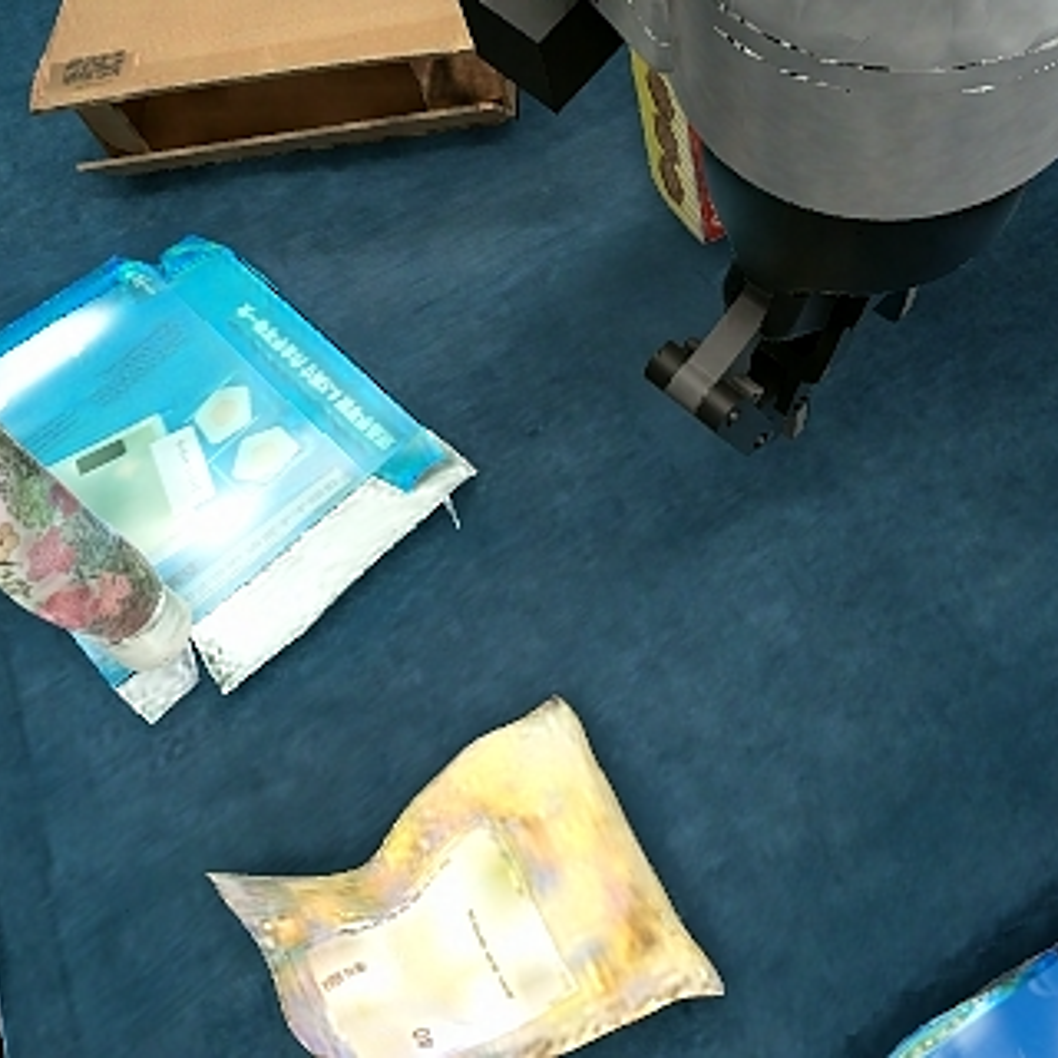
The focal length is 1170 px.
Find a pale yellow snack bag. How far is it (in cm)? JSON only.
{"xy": [510, 851], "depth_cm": 36.8}
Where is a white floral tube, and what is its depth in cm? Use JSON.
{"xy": [57, 560], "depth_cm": 38.5}
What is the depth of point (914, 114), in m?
0.18
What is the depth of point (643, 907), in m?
0.37
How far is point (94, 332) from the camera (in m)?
0.54
